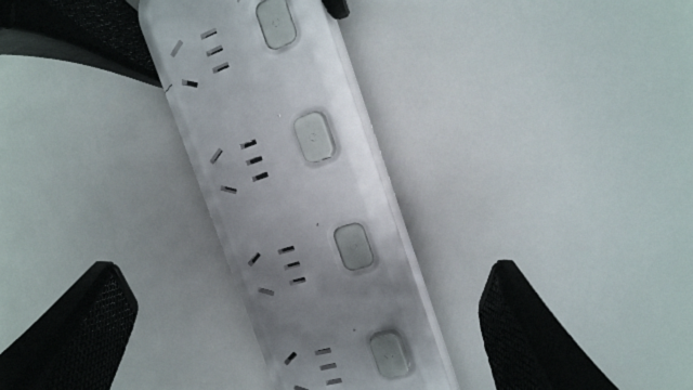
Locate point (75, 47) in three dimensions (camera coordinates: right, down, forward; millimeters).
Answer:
(-87, -48, 143)

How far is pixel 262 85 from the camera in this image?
0.16 metres

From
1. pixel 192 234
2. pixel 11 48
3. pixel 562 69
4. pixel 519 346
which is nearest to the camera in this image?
pixel 519 346

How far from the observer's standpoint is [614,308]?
0.17m

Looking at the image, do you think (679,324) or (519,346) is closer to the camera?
(519,346)

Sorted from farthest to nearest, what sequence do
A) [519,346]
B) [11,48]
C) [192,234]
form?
[192,234] > [11,48] > [519,346]

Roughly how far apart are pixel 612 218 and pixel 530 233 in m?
0.03

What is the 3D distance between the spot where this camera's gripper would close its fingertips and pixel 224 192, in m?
0.07

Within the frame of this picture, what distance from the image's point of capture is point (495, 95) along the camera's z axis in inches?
6.63

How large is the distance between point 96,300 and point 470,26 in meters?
0.15

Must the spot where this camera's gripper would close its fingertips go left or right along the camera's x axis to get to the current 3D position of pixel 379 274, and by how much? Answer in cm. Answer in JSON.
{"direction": "right", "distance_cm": 2.3}

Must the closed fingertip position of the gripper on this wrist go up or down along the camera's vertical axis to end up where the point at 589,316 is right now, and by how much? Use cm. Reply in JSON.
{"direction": "down", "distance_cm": 2.3}

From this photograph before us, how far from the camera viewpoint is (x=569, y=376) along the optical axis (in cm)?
8.7

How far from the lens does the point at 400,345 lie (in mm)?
161

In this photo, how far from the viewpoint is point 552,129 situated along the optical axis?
16.6 cm

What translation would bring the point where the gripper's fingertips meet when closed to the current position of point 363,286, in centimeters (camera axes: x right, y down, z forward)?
(1.7, 0.9, 4.0)

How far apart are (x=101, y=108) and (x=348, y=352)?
16.1 cm

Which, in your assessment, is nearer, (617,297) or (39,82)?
(617,297)

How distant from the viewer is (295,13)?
0.15 meters

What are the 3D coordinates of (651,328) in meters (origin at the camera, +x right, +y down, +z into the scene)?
(0.116, 0.051, 0.169)

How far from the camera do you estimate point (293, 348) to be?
0.17 meters

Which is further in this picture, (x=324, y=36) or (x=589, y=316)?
(x=589, y=316)

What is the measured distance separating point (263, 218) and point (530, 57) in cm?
11.6

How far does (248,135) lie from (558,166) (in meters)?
0.12

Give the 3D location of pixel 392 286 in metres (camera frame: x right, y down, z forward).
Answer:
(0.017, 0.033, 0.160)

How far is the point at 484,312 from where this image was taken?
0.399 ft

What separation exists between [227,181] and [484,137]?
0.10 m
